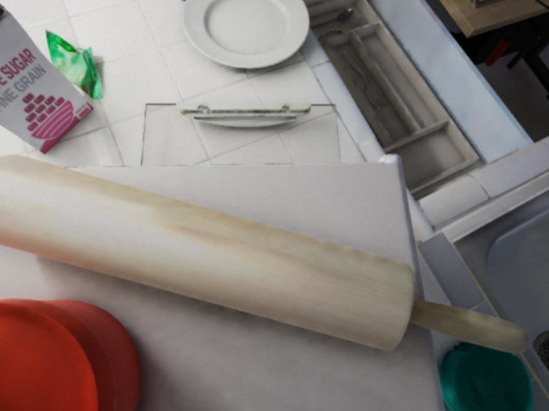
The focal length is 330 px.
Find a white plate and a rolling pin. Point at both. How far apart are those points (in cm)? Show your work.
White plate: pixel (215, 23), depth ≈ 56.6 cm
Rolling pin: pixel (320, 298), depth ≈ 19.3 cm
Gap across the image ≈ 40.1 cm
Depth gap = 56.6 - 19.3 = 37.3 cm
Total distance = √(gap across the image² + depth gap²) = √(40.1² + 37.3²) = 54.8 cm
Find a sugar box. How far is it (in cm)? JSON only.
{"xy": [8, 58], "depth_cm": 36.3}
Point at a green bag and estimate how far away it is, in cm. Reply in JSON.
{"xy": [84, 66], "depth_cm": 49.6}
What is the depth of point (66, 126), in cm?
47.4
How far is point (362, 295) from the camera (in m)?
0.194
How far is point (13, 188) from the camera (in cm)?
19.2
